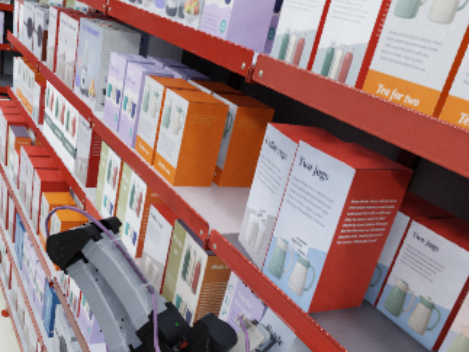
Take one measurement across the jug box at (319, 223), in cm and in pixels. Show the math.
Real size ≈ 19.3 cm
Opposite edges: (280, 208), (383, 248)
Size in pixels = √((383 − 280)² + (248 − 208)²) = 110 px
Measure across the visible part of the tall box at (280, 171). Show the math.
Real size ≈ 27.6 cm
Opposite edges: (238, 239), (309, 126)
Size in pixels = √((309 − 238)² + (239 − 126)²) = 133 px
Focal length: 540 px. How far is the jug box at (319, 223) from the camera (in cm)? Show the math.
Depth = focal length × real size / size in pixels = 540 × 19.3 / 110 = 94.7 cm
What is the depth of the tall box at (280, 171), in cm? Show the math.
Depth = focal length × real size / size in pixels = 540 × 27.6 / 133 = 112.1 cm
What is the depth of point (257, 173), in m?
1.11
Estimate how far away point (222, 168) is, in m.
1.46
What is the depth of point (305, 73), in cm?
90.2
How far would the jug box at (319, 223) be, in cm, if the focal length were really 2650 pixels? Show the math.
Depth = focal length × real size / size in pixels = 2650 × 19.3 / 110 = 465.0 cm
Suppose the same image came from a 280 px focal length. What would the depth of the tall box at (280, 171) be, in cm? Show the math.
Depth = focal length × real size / size in pixels = 280 × 27.6 / 133 = 58.1 cm
